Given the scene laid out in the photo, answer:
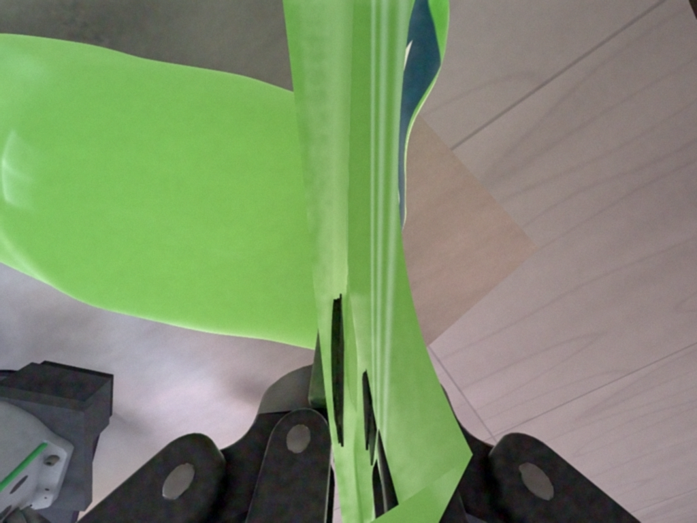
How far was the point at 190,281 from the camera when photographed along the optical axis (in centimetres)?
14.5

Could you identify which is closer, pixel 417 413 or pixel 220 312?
pixel 417 413

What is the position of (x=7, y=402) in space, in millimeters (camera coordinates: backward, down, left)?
(-282, 176, 426)

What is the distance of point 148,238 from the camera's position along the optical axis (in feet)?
0.437

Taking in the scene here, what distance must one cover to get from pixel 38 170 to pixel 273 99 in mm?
135

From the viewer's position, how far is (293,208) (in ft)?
0.447

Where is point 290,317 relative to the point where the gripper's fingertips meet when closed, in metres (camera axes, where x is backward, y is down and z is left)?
(-0.081, 0.019, 0.044)

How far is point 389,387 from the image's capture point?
0.094ft

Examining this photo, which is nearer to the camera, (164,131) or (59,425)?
(164,131)

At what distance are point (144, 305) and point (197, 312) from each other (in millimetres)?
37

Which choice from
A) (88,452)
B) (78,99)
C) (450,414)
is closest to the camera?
(450,414)

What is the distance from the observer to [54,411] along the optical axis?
0.291 metres

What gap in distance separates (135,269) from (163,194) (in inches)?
2.06

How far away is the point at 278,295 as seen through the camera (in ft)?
0.505

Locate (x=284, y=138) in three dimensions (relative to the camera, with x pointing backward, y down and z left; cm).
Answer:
(-13.9, -7.6, 3.9)

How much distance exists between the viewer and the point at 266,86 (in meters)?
0.169

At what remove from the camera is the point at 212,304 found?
6.16 inches

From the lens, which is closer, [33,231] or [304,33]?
[304,33]

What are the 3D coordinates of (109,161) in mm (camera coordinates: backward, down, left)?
(-124, -55, 131)

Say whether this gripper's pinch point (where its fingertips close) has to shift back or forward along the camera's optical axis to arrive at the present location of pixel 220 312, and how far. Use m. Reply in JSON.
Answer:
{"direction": "forward", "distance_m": 0.075}

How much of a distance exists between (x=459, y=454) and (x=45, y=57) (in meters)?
0.280

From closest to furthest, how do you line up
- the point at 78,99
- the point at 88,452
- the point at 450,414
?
the point at 450,414 → the point at 78,99 → the point at 88,452

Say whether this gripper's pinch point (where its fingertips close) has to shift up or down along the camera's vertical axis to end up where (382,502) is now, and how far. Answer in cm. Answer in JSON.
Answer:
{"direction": "down", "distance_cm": 3.2}

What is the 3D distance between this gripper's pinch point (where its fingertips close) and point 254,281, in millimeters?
87

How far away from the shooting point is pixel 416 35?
0.362 ft

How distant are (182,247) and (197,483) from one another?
0.132 meters

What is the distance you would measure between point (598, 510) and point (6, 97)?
280 mm
